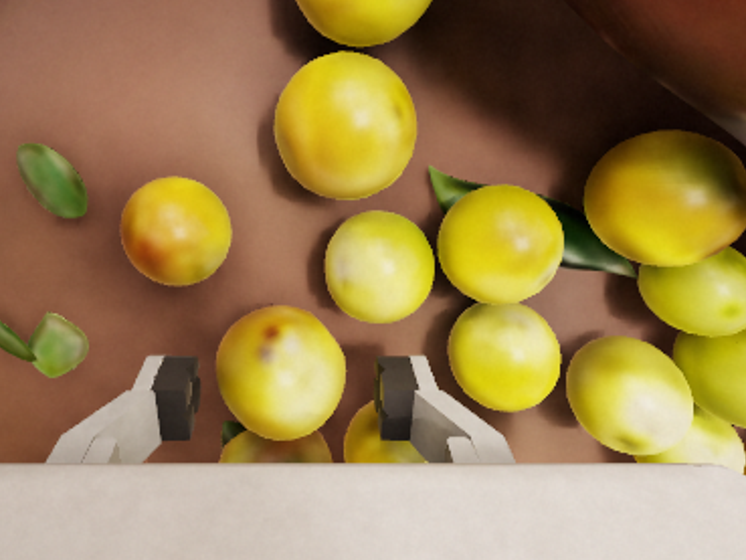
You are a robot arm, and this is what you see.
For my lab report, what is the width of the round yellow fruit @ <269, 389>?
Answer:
approx. 3.9 centimeters
